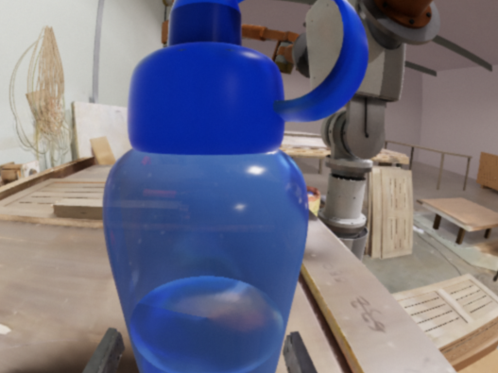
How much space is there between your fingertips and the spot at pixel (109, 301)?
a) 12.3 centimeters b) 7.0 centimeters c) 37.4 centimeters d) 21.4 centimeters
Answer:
d
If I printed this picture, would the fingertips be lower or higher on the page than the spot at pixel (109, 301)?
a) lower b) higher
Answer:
a
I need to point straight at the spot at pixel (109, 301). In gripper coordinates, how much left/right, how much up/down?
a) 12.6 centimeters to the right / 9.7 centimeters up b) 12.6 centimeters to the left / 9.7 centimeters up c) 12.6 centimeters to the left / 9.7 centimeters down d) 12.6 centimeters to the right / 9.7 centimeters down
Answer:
c
